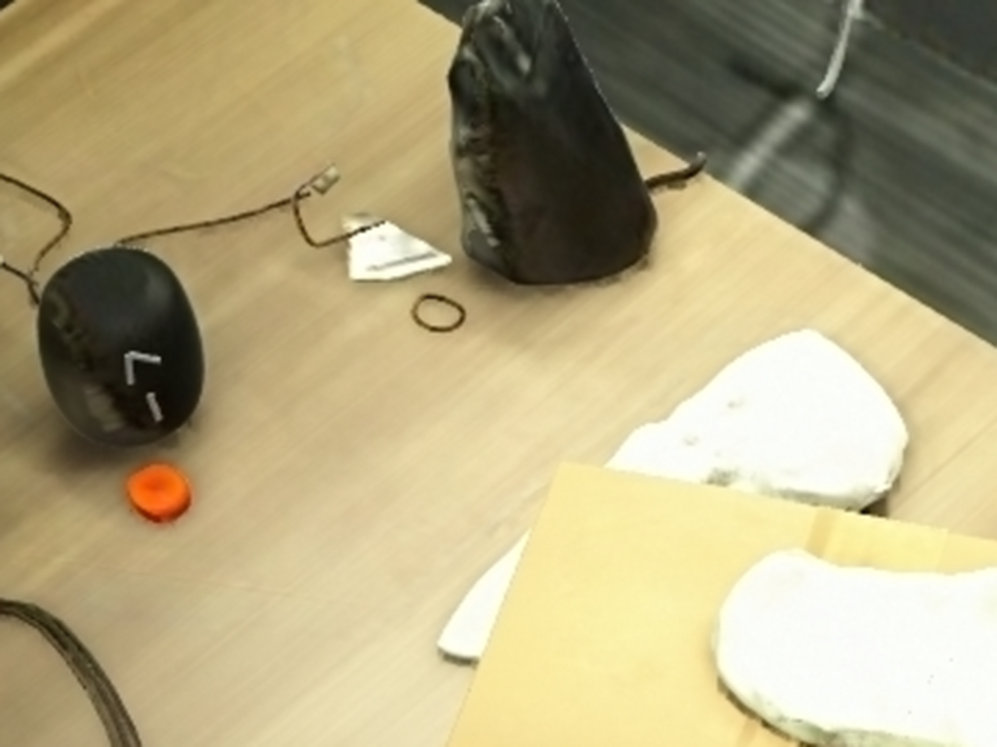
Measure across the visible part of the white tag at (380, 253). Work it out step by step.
True size ≈ 5.3 cm
Opposite edges: (346, 258), (431, 246)
Size in the image = √((431 − 346)² + (258 − 246)²) = 86 px
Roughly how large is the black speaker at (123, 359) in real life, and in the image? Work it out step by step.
True size ≈ 11.9 cm
Opposite edges: (96, 249), (144, 444)
Size in the image = √((144 − 96)² + (444 − 249)²) = 201 px
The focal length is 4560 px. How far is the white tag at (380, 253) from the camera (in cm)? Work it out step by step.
Distance = focal length × true size ÷ size in the image = 4560 × 5.3 ÷ 86 = 281.0 cm
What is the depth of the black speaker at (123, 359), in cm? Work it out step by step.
Distance = focal length × true size ÷ size in the image = 4560 × 11.9 ÷ 201 = 270.0 cm
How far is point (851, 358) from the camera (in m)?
2.76
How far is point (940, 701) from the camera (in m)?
2.19
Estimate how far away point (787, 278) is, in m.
2.82
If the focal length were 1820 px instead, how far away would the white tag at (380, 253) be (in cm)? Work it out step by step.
Distance = focal length × true size ÷ size in the image = 1820 × 5.3 ÷ 86 = 112.2 cm
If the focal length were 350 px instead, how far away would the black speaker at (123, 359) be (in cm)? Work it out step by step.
Distance = focal length × true size ÷ size in the image = 350 × 11.9 ÷ 201 = 20.7 cm
